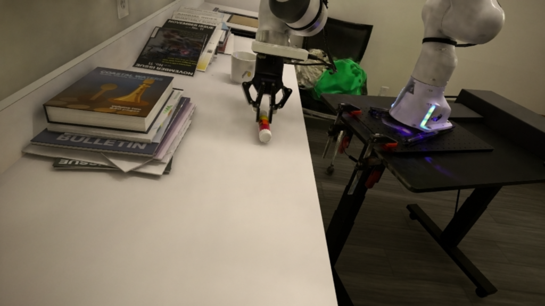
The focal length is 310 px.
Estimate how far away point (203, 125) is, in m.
0.789
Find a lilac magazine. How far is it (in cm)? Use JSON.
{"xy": [162, 150], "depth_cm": 62.7}
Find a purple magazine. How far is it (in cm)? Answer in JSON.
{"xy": [182, 109], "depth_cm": 76.9}
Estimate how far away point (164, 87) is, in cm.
73.5
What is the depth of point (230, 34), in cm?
151.3
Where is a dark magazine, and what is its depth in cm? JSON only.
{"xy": [160, 42], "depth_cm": 111.7}
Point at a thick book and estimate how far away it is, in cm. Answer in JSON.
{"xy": [122, 104], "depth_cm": 63.2}
